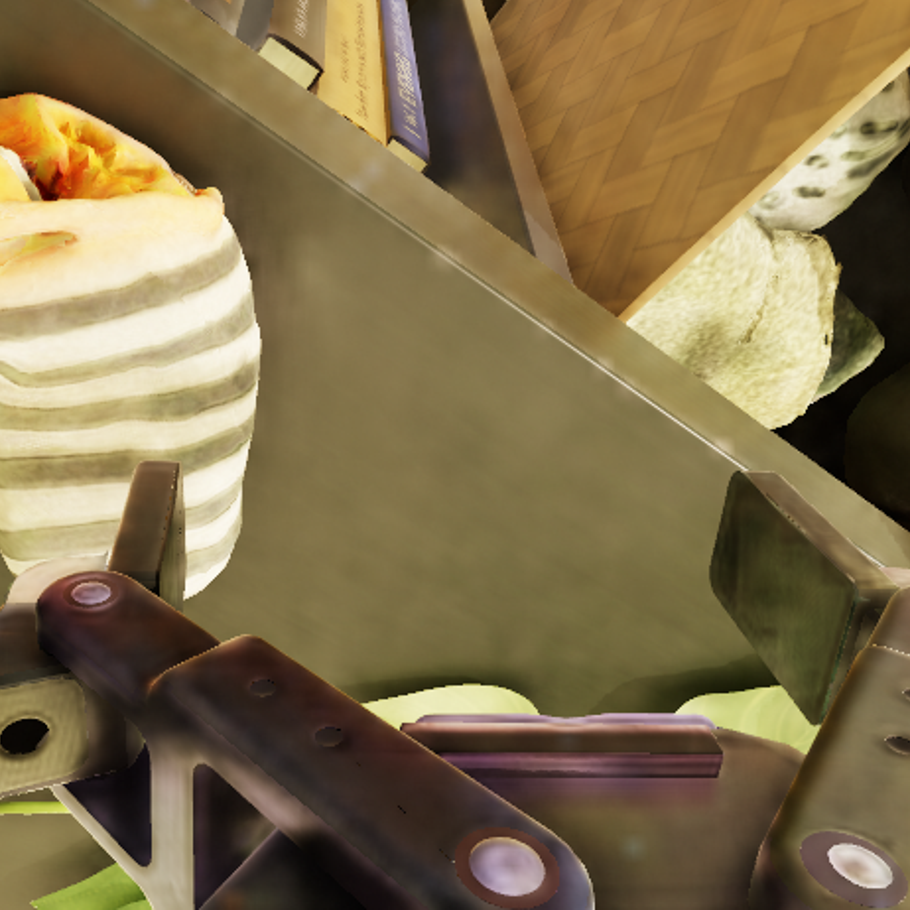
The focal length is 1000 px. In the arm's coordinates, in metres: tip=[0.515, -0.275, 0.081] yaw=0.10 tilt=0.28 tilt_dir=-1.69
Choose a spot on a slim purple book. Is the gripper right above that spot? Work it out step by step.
Slim purple book: at (398, 46)
Going straight down, the gripper lands at: (424, 288)
Offset right in the image ≈ 0.004 m
Offset up in the image ≈ -0.021 m (measured in the arm's xy plane; from this camera angle, the point appears above the landing spot)
Image right, in the arm's axes = (cos(yaw), sin(yaw)) = (cos(0.10), sin(0.10)) = (0.995, 0.100)
Image up, in the arm's axes = (-sin(yaw), cos(yaw)) = (-0.100, 0.995)
Move = offset right × image right + offset up × image up = 0.004 × (0.995, 0.100) + (-0.021) × (-0.100, 0.995) = (0.006, -0.020) m
Goal = tip + move = (0.515, -0.275) + (0.006, -0.020) = (0.521, -0.295) m
Length of the move = √(0.006² + (-0.020)²) = 0.021 m
Lined up (within 0.02 m)? 0.021 ≥ 0.02, so no
